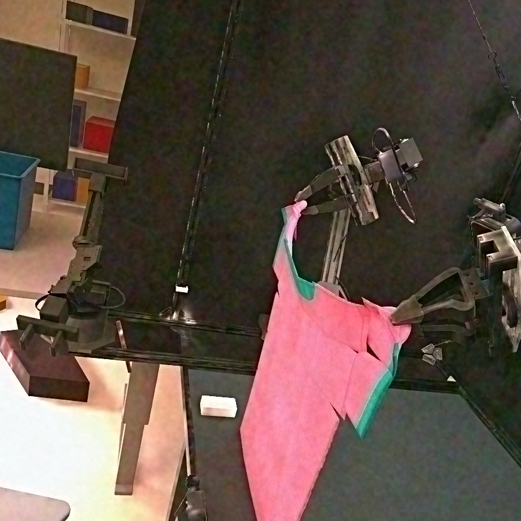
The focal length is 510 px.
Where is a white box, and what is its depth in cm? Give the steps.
Location: (222, 404)
Opposite edges: (200, 405), (236, 408)
Size in pixels = √((236 - 200)² + (408 - 405)²) = 36 px
Physical size ≈ 7.3 cm
Distance from the camera = focal length × physical size / size in pixels = 510 × 7.3 / 36 = 103.4 cm
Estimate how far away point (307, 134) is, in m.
1.176
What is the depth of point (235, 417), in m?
1.027
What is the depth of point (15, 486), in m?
1.651
